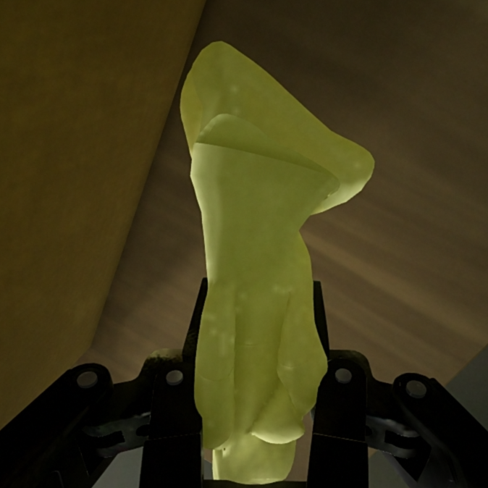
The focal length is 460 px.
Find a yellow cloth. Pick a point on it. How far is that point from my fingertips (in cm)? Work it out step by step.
Where the fingertips would meet: pixel (261, 296), depth ≈ 16.4 cm
Yellow cloth: pixel (313, 169), depth ≈ 13.6 cm
Ahead = object depth − fingertip depth = 13.6 − 16.4 = -2.8 cm
Right of the fingertips ≈ 1.6 cm
Down from the fingertips ≈ -4.1 cm
Straight-line distance = √(ahead² + right² + down²) = √((-2.8)² + 1.6² + (-4.1)²) = 5.2 cm
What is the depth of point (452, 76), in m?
0.24
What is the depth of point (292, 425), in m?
0.11
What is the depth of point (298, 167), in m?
0.13
